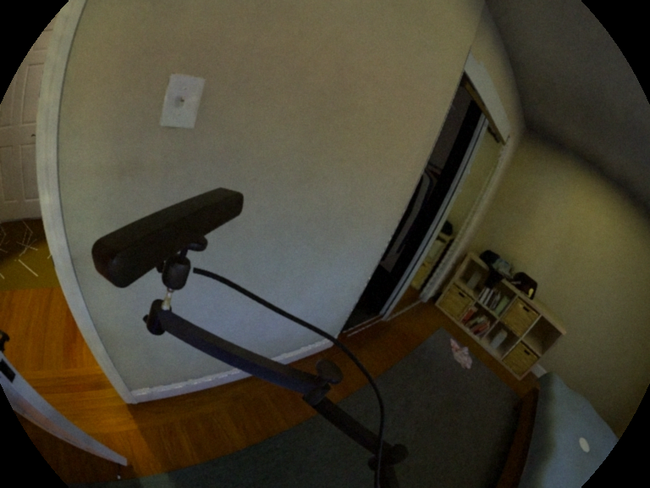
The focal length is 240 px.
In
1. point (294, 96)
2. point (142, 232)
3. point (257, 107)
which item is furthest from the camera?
point (294, 96)

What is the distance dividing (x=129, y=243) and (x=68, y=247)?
1.905 ft

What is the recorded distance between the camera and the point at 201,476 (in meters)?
0.632

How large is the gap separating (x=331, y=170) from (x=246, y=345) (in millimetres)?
876

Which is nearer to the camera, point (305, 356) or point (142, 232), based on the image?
point (142, 232)

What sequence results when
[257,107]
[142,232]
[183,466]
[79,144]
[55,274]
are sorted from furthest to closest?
[55,274] > [183,466] > [257,107] > [79,144] > [142,232]

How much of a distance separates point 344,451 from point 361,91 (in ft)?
5.378

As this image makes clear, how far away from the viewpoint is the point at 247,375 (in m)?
1.225

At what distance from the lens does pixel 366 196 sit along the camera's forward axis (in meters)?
0.964

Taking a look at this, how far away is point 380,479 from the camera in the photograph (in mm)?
164

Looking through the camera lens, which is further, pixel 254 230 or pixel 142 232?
pixel 254 230

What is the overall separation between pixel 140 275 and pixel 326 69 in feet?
2.190

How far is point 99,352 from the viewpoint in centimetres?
54.9

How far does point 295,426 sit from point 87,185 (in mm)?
1372

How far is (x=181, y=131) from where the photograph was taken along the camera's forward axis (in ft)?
1.467

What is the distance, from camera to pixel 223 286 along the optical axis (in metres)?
0.785

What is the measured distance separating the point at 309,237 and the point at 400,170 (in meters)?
0.501

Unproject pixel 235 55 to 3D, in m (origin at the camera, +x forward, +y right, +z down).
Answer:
(0.410, -0.202, -0.426)

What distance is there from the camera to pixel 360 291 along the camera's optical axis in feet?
4.692

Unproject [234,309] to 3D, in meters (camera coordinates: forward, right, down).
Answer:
(0.880, -0.350, 0.255)

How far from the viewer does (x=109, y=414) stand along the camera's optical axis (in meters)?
0.645

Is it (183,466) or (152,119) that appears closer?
(152,119)

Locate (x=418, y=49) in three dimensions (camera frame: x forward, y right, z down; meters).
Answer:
(0.657, 0.349, -0.724)
